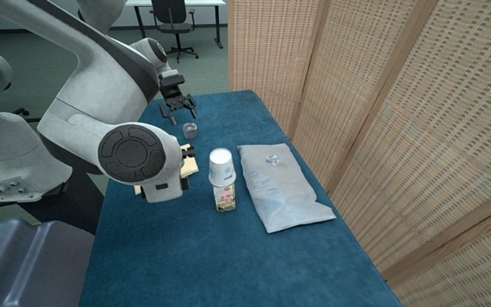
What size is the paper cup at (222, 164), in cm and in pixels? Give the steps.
Real span ≈ 10.0 cm
Endpoints: (222, 148), (222, 186)
Apparent span = 186 - 148 = 38 px
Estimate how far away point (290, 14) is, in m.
1.070
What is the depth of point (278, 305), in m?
0.461
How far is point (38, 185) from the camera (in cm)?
62.1
